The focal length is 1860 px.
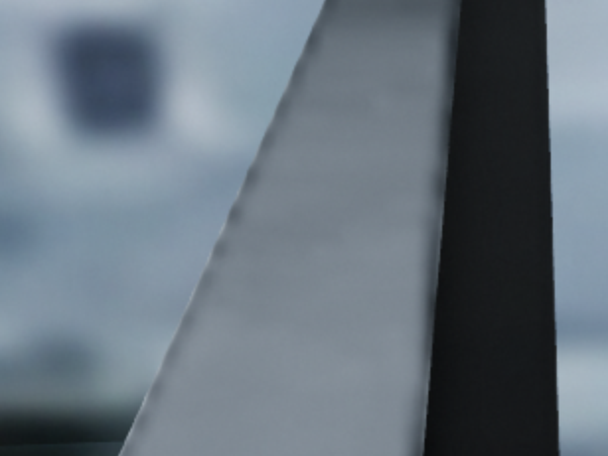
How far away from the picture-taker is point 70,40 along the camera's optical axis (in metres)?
0.083

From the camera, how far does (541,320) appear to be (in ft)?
0.150

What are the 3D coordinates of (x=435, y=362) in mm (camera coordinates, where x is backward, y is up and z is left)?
(-44, -3, -3)

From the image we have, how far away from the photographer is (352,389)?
0.042m

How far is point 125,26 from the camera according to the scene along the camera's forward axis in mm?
82

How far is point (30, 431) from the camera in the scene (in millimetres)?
93

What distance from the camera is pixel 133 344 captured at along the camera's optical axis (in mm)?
90

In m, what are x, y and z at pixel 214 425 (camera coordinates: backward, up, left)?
(-0.041, -0.004, 0.002)

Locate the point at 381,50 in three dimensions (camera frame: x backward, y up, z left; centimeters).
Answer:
(-6.0, 0.6, -0.2)

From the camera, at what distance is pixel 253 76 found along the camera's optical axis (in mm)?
83

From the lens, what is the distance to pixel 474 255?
0.160ft

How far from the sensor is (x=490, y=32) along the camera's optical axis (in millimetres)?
62
